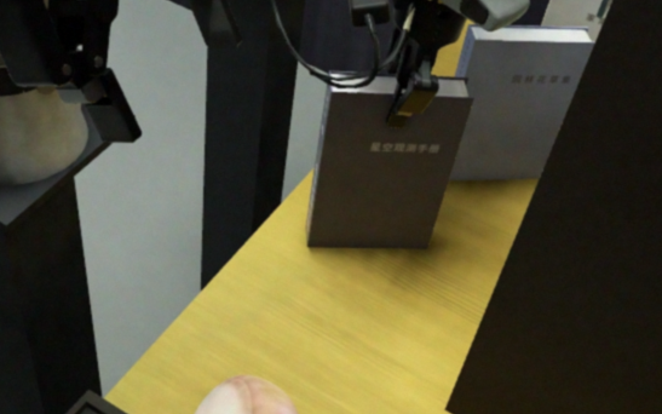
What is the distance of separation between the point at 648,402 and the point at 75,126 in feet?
2.017

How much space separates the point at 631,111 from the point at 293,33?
37.53 inches

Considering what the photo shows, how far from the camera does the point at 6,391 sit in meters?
1.268

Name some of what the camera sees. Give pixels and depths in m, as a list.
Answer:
- dark book (349, 191): 1.070 m

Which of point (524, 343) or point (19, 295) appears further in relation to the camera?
point (19, 295)

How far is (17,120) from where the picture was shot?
2.787 ft

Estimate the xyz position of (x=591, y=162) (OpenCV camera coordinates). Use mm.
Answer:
(181, -31, 604)

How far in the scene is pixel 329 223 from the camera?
1.111m

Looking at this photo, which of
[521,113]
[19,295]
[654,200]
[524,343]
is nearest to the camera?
[654,200]

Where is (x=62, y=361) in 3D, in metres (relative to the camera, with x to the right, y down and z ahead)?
(-0.373, 0.214, 1.227)

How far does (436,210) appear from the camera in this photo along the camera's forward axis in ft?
3.635

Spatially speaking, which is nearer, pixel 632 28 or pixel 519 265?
pixel 632 28

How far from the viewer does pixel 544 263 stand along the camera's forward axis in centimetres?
68.4

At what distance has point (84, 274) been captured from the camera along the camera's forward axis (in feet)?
3.845

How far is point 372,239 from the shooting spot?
3.743 ft

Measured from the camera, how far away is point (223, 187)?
65.49 inches

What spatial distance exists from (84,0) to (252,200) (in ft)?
4.139

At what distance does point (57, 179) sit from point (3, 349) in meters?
0.381
